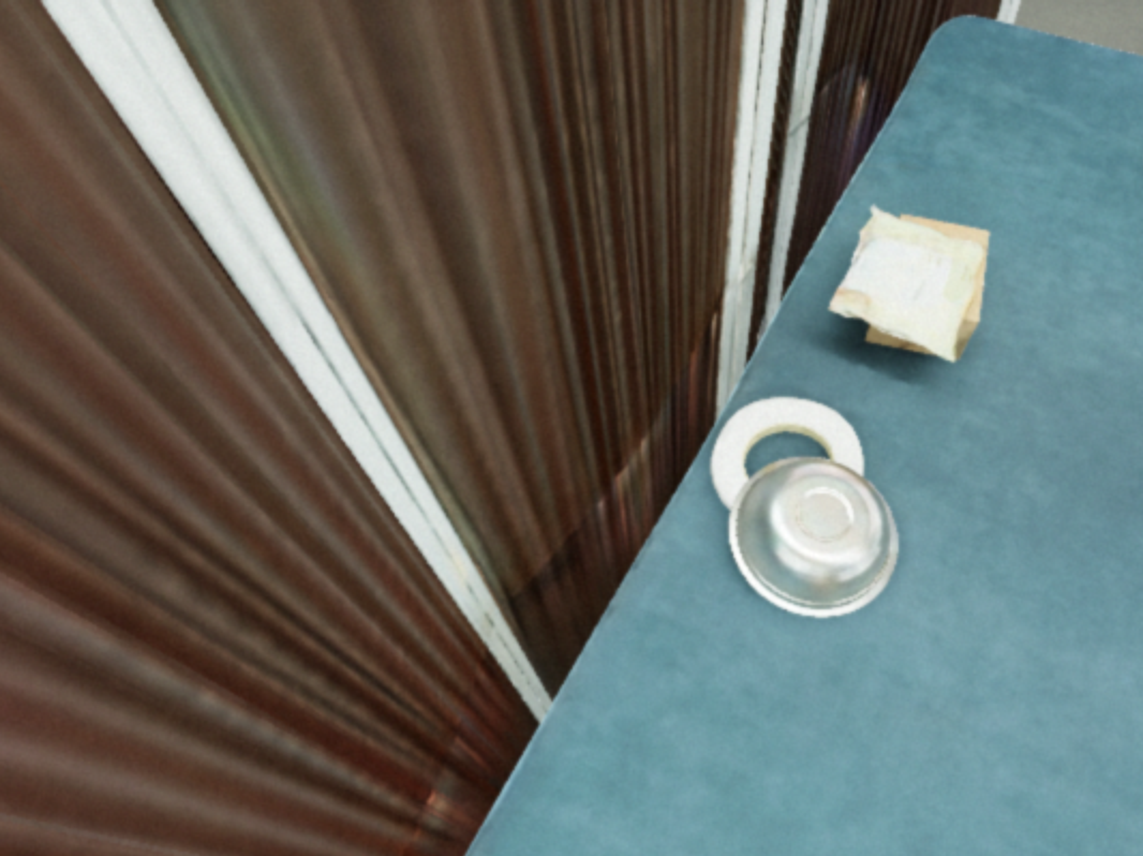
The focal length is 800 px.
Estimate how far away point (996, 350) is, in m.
0.73
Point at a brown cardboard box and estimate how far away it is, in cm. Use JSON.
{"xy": [970, 325], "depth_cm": 68.1}
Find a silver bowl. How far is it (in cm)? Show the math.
Pixel: (809, 507)
Opposite edges: (752, 476), (874, 598)
Span in pixels = sqrt((874 - 752)^2 + (598 - 476)^2) = 173 px
Physical span ≈ 13.1 cm
Distance from the camera = focal length * physical span / span in pixels = 800 * 13.1 / 173 = 60.6 cm
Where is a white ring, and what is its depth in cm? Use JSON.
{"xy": [730, 483], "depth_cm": 65.4}
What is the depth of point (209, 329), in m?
0.32
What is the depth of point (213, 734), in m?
0.34
